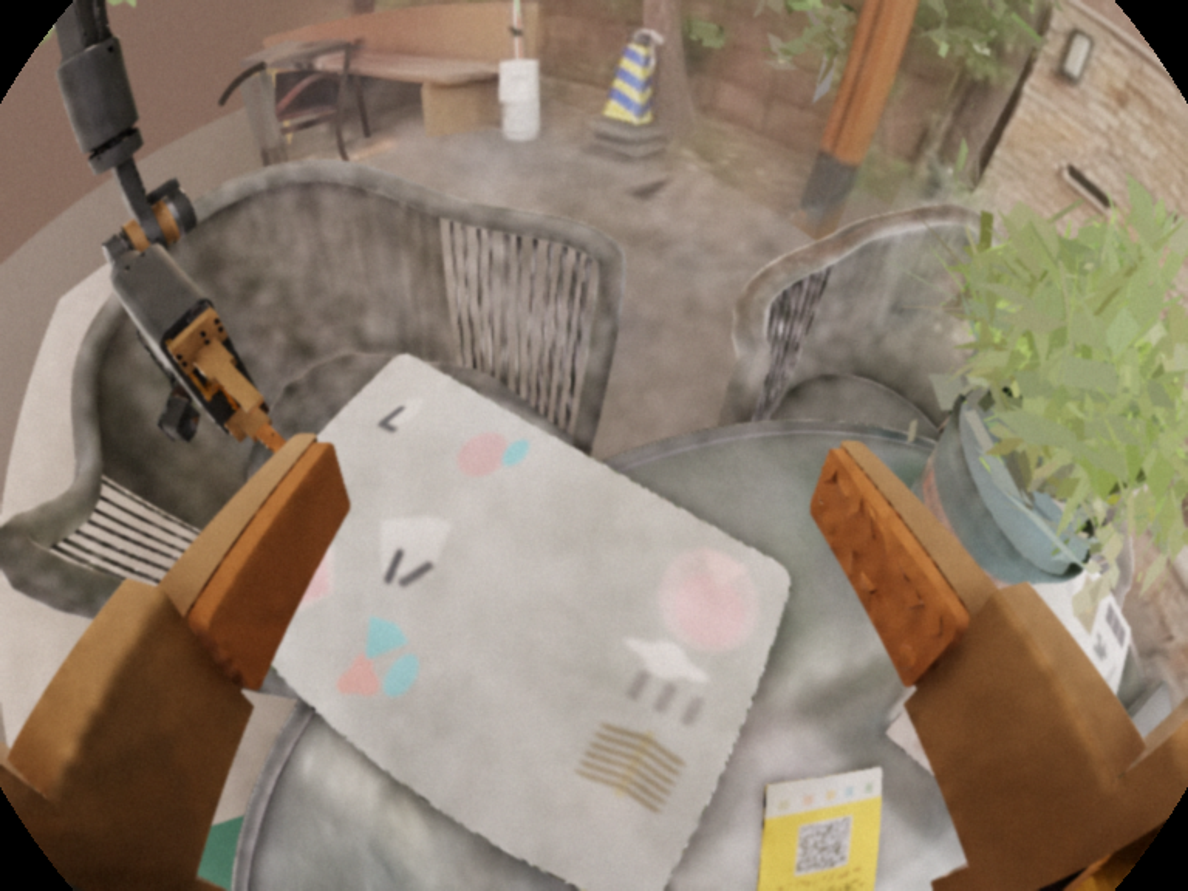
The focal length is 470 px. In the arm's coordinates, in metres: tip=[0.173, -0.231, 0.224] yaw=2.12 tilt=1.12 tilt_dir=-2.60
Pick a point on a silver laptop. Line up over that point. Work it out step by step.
Silver laptop: at (497, 647)
Where the gripper would land: (565, 656)
Gap right in the image ≈ -0.034 m
Gap up in the image ≈ 0.003 m
Image right, in the arm's axes = (cos(yaw), sin(yaw)) = (cos(2.12), sin(2.12)) = (-0.522, 0.853)
Image up, in the arm's axes = (-sin(yaw), cos(yaw)) = (-0.853, -0.522)
Move = gap right × image right + gap up × image up = -0.034 × (-0.522, 0.853) + 0.003 × (-0.853, -0.522) = (0.015, -0.031) m
Target = tip + move = (0.173, -0.231) + (0.015, -0.031) = (0.188, -0.262) m
Distance to move = √(0.015² + (-0.031)²) = 0.034 m
Lined up before the move (within 0.02 m)? 0.034 ≥ 0.02, so no
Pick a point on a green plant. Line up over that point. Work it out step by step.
Green plant: at (1021, 514)
Where the gripper would land: (565, 656)
Gap right in the image ≈ 0.267 m
Gap up in the image ≈ 0.038 m
Image right, in the arm's axes = (cos(yaw), sin(yaw)) = (cos(2.12), sin(2.12)) = (-0.522, 0.853)
Image up, in the arm's axes = (-sin(yaw), cos(yaw)) = (-0.853, -0.522)
Move = gap right × image right + gap up × image up = 0.267 × (-0.522, 0.853) + 0.038 × (-0.853, -0.522) = (-0.172, 0.208) m
Target = tip + move = (0.173, -0.231) + (-0.172, 0.208) = (0.001, -0.023) m
Distance to move = √((-0.172)² + 0.208²) = 0.270 m
Lined up before the move (within 0.02 m)? 0.270 ≥ 0.02, so no
